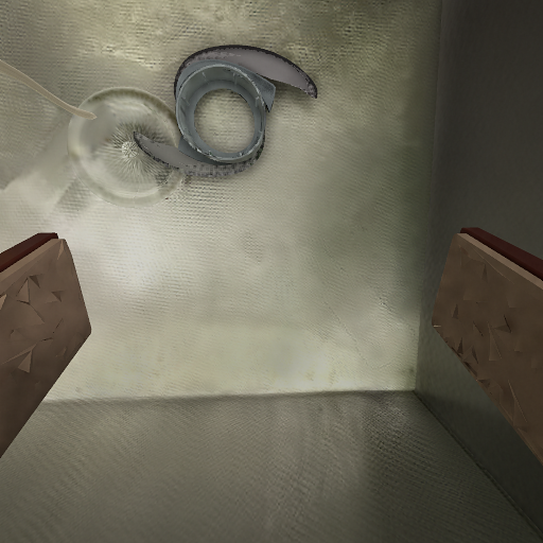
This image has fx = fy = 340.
Guess how far the grey food processor blade at (x=188, y=87) is from the lens. [centimeters] Roughly is fine. Reply in plain English. Answer: The image puts the grey food processor blade at (x=188, y=87) at a depth of 24 centimeters.
How far is the surface at (x=467, y=87) to the long thin beige strip at (x=22, y=80)? [centimeters] Roughly is fine. Reply in plain English. Answer: In the real scene, the surface at (x=467, y=87) and the long thin beige strip at (x=22, y=80) are separated by 27 centimeters, point to point.
Checking: how far is the surface at (x=453, y=168) from the grey food processor blade at (x=188, y=87)? [centimeters] Roughly is fine. Reply in plain English. Answer: As the crow flies, the surface at (x=453, y=168) to the grey food processor blade at (x=188, y=87) is 20 centimeters.
What's the distance from my viewpoint to the long thin beige strip at (x=22, y=80)? [centimeters] Roughly is fine. Reply in plain English. Answer: Judging by eye, the long thin beige strip at (x=22, y=80) is 17 centimeters from the camera.
So how far is the surface at (x=272, y=81) from the surface at (x=235, y=281)? [centimeters] Roughly is fine. Reply in plain English. Answer: Measured in 3D, the distance from the surface at (x=272, y=81) to the surface at (x=235, y=281) is 16 centimeters.
If I'm looking through this camera, how far away is the surface at (x=467, y=87)? [centimeters] Roughly is fine. Reply in plain English. Answer: The depth at the surface at (x=467, y=87) is 23 centimeters.
The surface at (x=211, y=7) is how far from the surface at (x=112, y=164)? [centimeters] Roughly is fine. Reply in plain English. Answer: Taking depth into account, the surface at (x=112, y=164) and the surface at (x=211, y=7) are 14 centimeters apart.
How far into the scene is the surface at (x=211, y=7), counting from the camera? [centimeters] Roughly is fine. Reply in plain English. Answer: Relative to the camera, the surface at (x=211, y=7) sits at a depth of 25 centimeters.
